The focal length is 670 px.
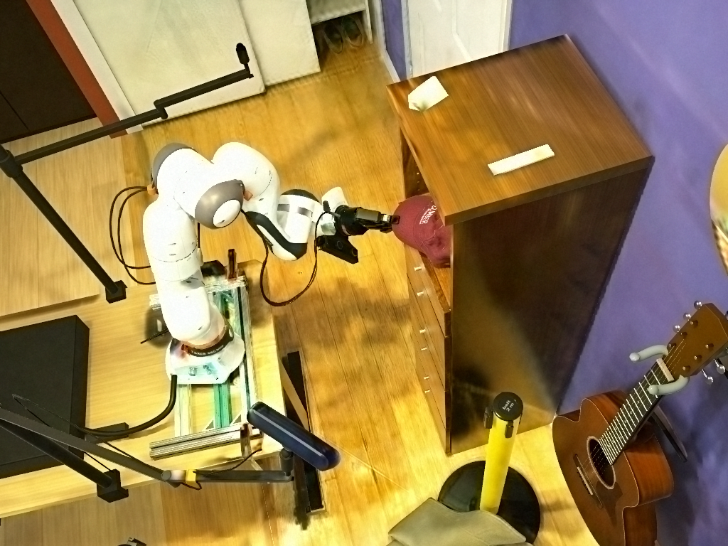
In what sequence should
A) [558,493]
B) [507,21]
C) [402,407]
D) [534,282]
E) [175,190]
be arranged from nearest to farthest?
[175,190]
[534,282]
[507,21]
[558,493]
[402,407]

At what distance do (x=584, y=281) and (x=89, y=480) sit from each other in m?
1.381

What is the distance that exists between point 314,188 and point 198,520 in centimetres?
155.6

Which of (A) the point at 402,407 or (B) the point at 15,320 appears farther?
(A) the point at 402,407

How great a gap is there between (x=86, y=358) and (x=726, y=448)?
5.491 ft

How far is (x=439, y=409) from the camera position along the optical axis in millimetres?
2281

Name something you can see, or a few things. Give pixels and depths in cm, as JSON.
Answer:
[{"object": "white rectangular block", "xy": [512, 161], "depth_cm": 127.1}, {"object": "guitar", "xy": [632, 466], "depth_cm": 141.9}, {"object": "drawer", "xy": [431, 285], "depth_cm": 161.1}, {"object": "small white card", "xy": [431, 93], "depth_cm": 136.4}]

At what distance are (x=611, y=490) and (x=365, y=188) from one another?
1.961m

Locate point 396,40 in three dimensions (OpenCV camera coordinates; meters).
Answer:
(0.156, -1.122, 3.260)

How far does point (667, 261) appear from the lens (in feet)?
4.355

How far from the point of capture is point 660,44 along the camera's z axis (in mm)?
1138

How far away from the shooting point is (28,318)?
2.114m

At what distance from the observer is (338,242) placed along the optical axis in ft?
5.609

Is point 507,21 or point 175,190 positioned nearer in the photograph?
point 175,190

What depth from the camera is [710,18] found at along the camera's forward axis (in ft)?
3.262

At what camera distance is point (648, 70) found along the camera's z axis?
1.195 meters

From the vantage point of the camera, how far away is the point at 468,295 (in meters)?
1.497

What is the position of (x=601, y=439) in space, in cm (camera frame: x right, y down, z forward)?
(53.1, 37.1, 150.7)
